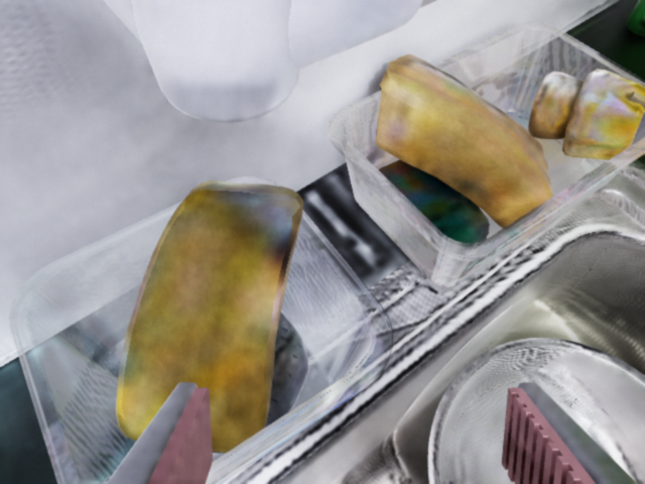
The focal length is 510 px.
<question>how much the gripper must go left-right, up-down and front-back for touching the small yellow-brown block at column 613, row 106?
[A] right: 5.4 inches, down: 3.1 inches, forward: 5.9 inches
[B] left: 5.4 inches, up: 3.1 inches, forward: 5.9 inches
[C] left: 5.4 inches, down: 3.1 inches, forward: 5.9 inches
[D] right: 5.4 inches, up: 3.1 inches, forward: 5.9 inches</question>
<answer>[D]</answer>
<question>I'm trying to aim at the yellow-brown sponge at column 428, row 141 — tell me the sideways and up/down shift.
[A] left: 1.8 inches, down: 2.4 inches
[B] right: 1.8 inches, up: 2.4 inches
[C] right: 1.8 inches, down: 2.4 inches
[D] left: 1.8 inches, up: 2.4 inches</question>
<answer>[B]</answer>
<question>How far apart are the fingertips and pixel column 173, row 316?
[A] 3.7 inches
[B] 6.7 inches
[C] 22.3 inches
[D] 12.3 inches</question>
<answer>[A]</answer>
<question>Which is nearer the gripper: pixel column 191, row 375, or pixel column 473, row 135?
[A] pixel column 191, row 375
[B] pixel column 473, row 135</question>
<answer>[A]</answer>
<question>How far must you still advance to be level with the yellow-brown sponge at column 428, row 141?
[A] 12.4 inches
[B] 8.6 inches
[C] 5.9 inches
[D] 18.0 inches</question>
<answer>[C]</answer>
